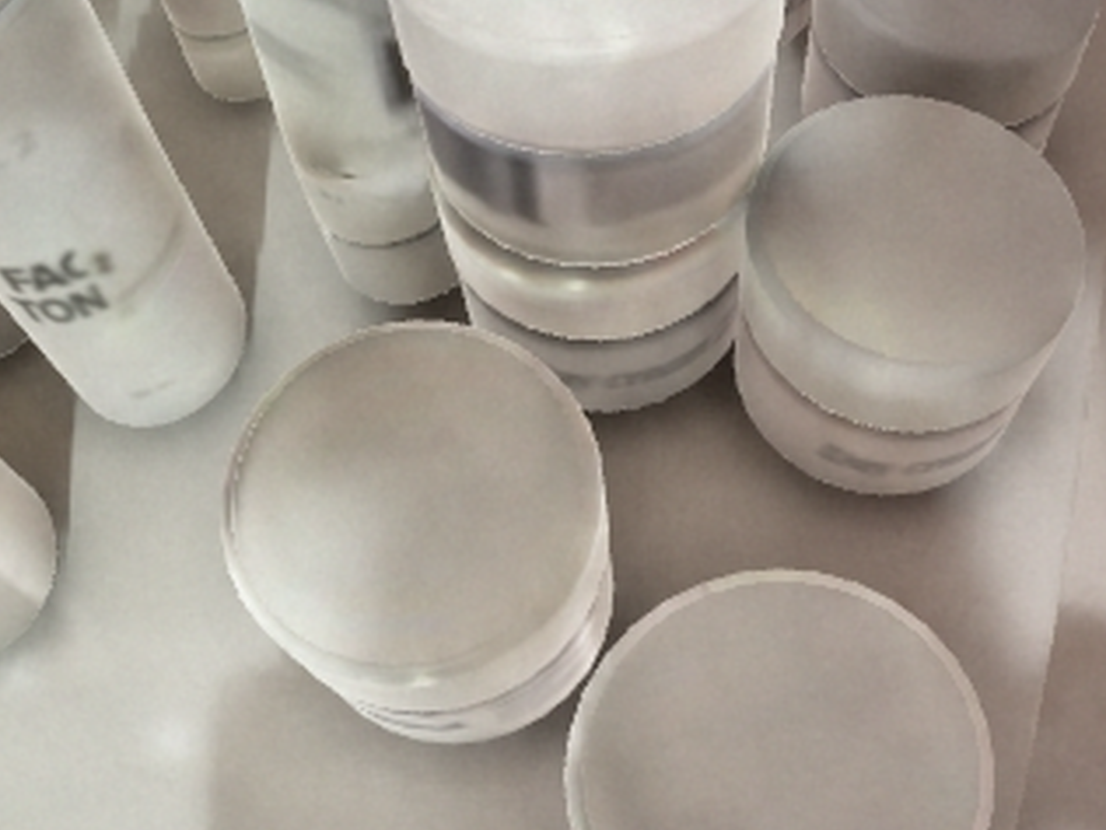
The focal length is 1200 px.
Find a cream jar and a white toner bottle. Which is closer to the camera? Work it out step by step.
Cream jar: pixel (761, 807), depth ~ 11.9 cm
White toner bottle: pixel (152, 323), depth ~ 16.1 cm
Comparison: 11.9 < 16.1
Closer: cream jar
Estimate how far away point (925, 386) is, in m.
0.146
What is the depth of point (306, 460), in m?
0.137
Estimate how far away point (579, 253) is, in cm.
14.6
